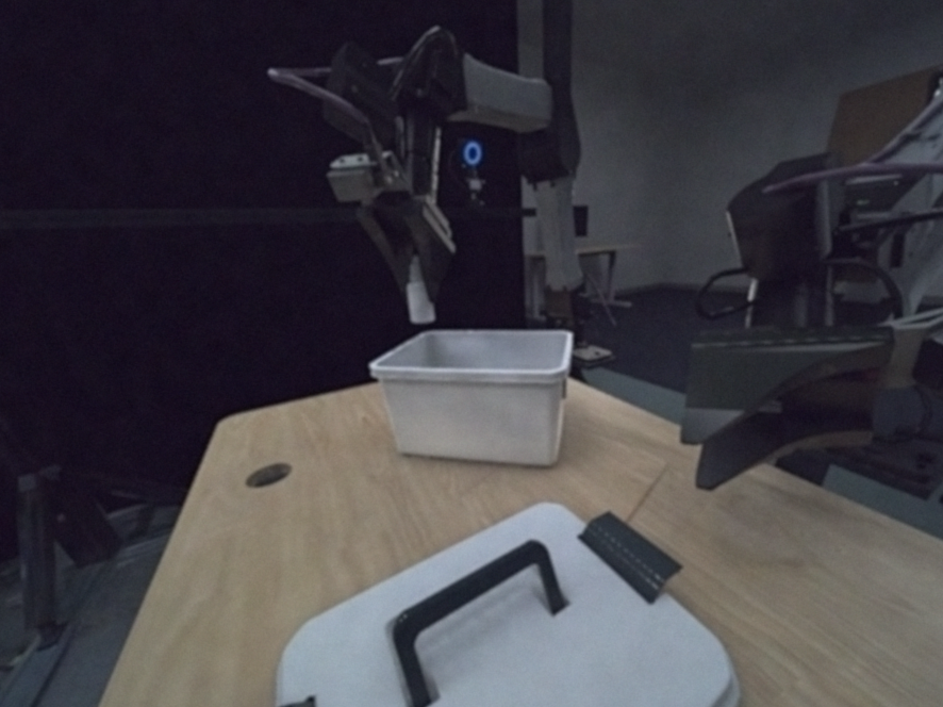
What depth would a depth sensor at the camera report for the white plastic box at (512, 382)?
[A] 0.37 meters
[B] 0.69 meters
A

width check, the white plastic box at (512, 382) vs 0.38 meters: is it wider
[A] No
[B] Yes
A

